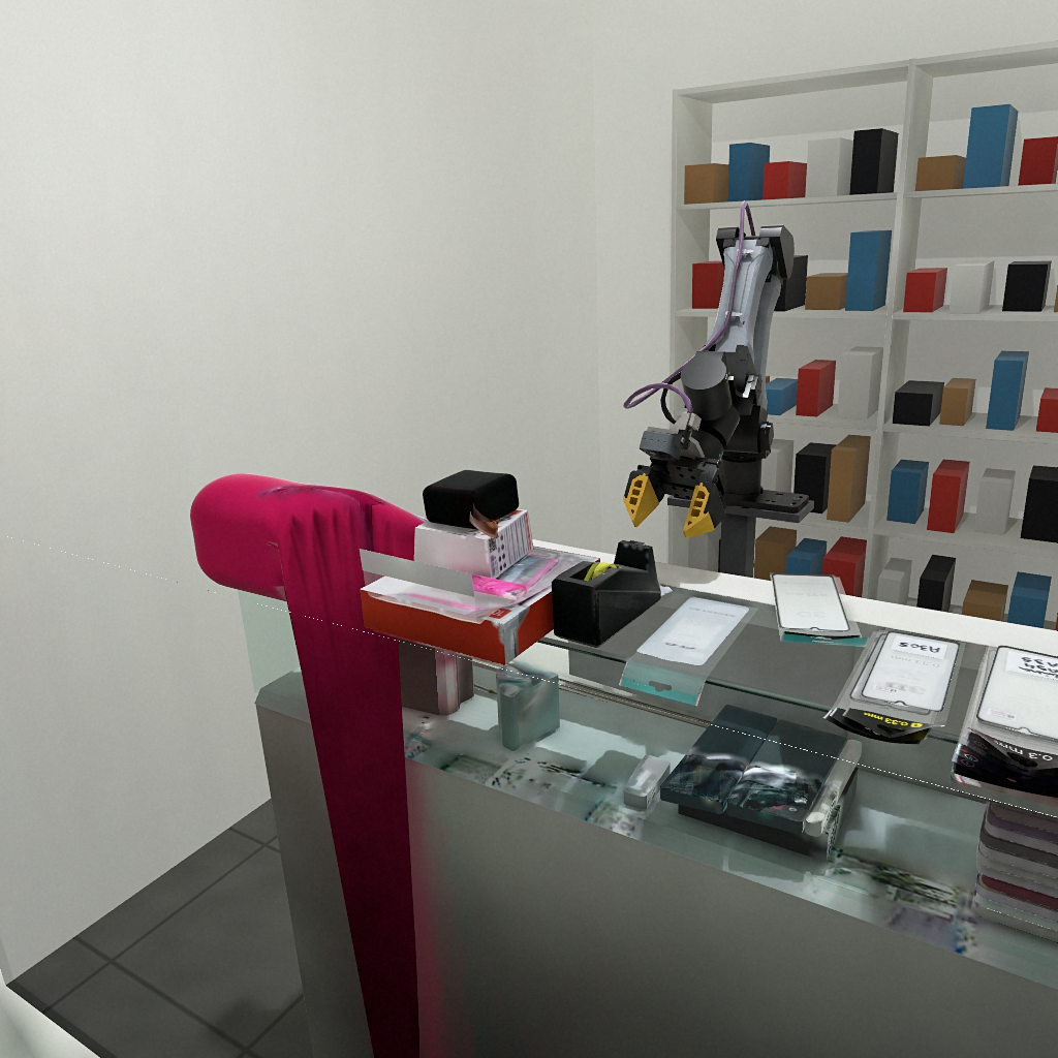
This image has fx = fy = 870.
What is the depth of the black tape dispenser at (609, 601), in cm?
98.6
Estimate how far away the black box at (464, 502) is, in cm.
102.6
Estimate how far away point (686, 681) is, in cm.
87.5
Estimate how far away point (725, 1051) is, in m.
1.005
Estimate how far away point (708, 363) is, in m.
1.101
